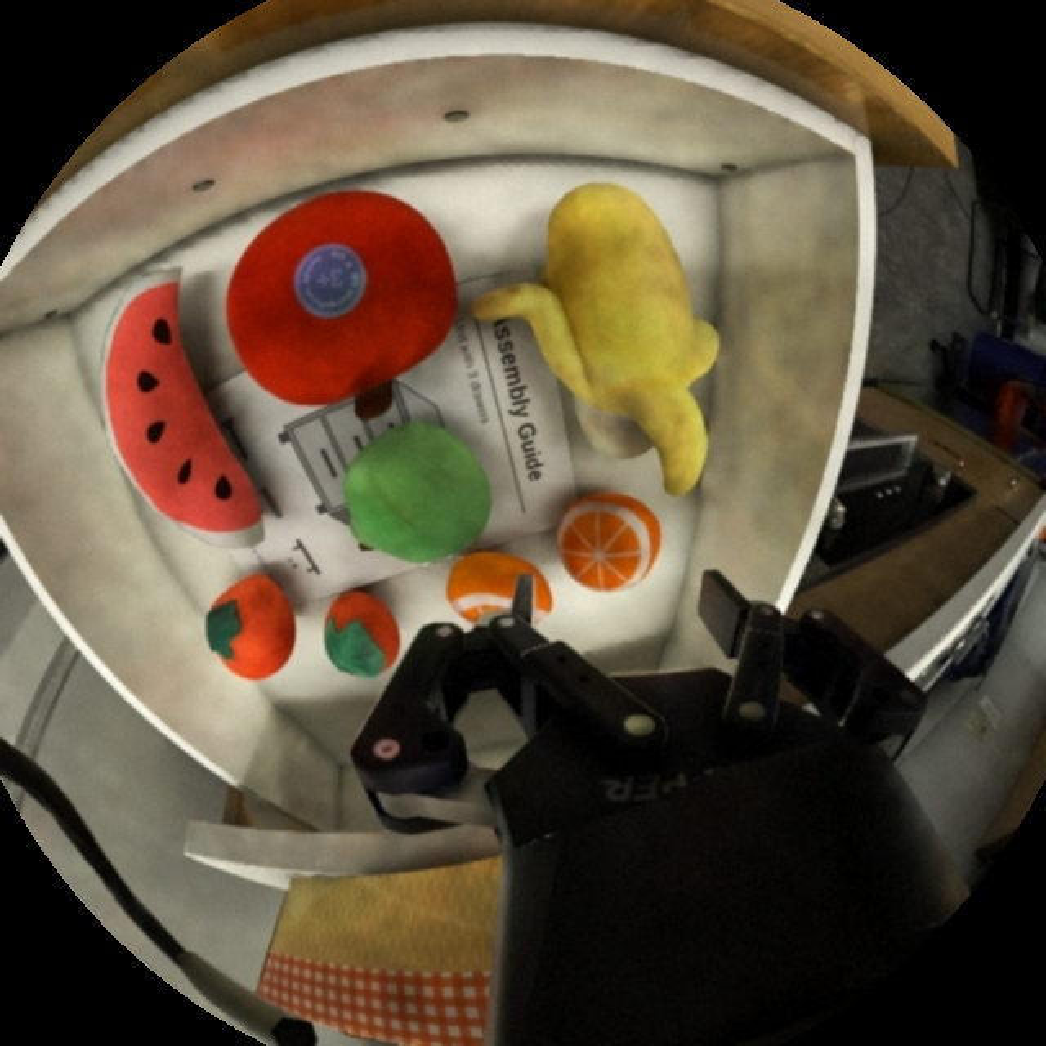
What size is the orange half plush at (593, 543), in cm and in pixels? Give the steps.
Real span ≈ 5.5 cm
Edge pixels: (557, 543), (659, 543)
Span in the image = 659 - 557 = 102 px
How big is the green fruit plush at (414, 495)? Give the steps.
Real span ≈ 5.7 cm
Edge pixels: (383, 433), (445, 557)
Span in the image = √((445 - 383)² + (557 - 433)²) = 139 px
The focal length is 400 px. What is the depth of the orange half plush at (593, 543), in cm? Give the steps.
Depth = focal length × real span / span in the image = 400 × 5.5 / 102 = 21.6 cm
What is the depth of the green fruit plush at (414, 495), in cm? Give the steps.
Depth = focal length × real span / span in the image = 400 × 5.7 / 139 = 16.4 cm
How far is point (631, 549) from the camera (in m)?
0.20
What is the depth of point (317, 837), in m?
0.17
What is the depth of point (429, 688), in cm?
8.9
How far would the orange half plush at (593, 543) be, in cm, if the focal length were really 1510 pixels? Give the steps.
Depth = focal length × real span / span in the image = 1510 × 5.5 / 102 = 81.4 cm
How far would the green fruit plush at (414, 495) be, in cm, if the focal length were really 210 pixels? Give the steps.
Depth = focal length × real span / span in the image = 210 × 5.7 / 139 = 8.6 cm
